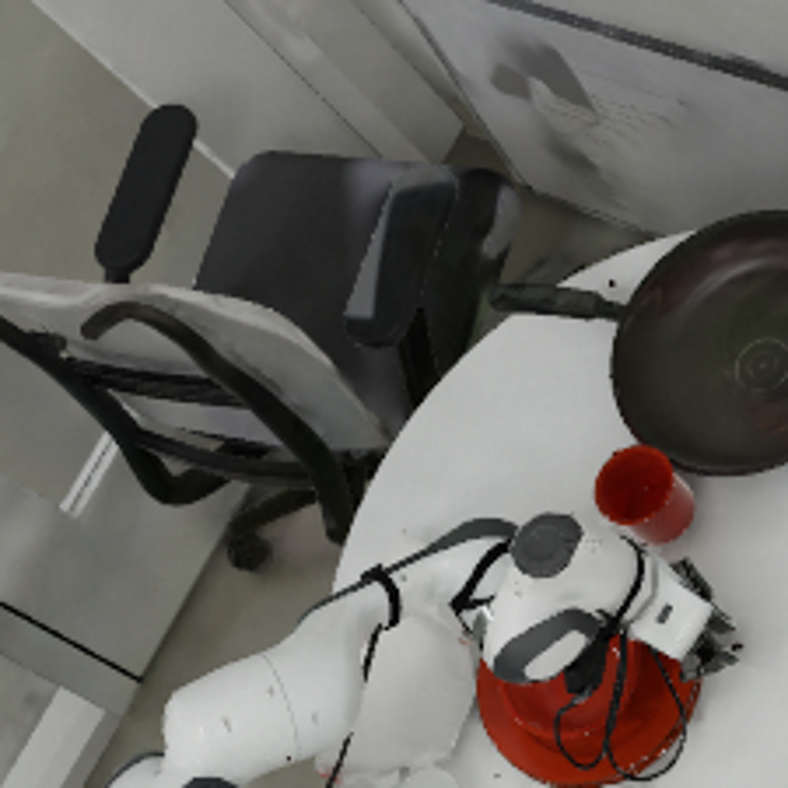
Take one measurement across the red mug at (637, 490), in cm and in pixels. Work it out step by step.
Real span ≈ 11.7 cm
Edges: (606, 459), (682, 535)
Span in the image = √((682 - 606)² + (535 - 459)²) = 107 px
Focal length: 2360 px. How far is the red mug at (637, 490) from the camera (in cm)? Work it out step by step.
Depth = focal length · real span / span in the image = 2360 · 11.7 / 107 = 258.1 cm
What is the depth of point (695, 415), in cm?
261.6
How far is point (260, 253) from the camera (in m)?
3.386
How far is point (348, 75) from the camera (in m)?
3.665
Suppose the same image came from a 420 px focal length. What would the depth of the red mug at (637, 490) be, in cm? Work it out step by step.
Depth = focal length · real span / span in the image = 420 · 11.7 / 107 = 45.9 cm
